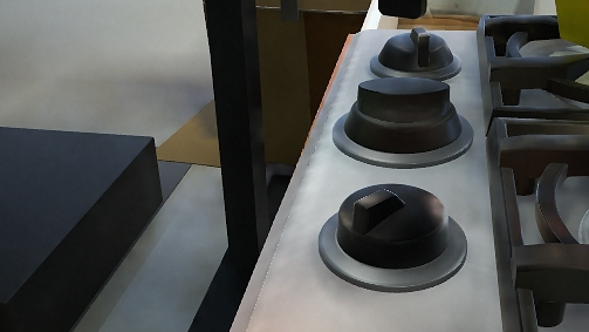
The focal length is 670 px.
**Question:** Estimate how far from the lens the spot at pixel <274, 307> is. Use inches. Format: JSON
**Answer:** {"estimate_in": 7.7}

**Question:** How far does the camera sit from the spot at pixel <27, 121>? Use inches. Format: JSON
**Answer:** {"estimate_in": 68.1}

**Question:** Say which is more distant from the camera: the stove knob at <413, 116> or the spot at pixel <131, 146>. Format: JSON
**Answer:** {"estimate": "spot at pixel <131, 146>"}

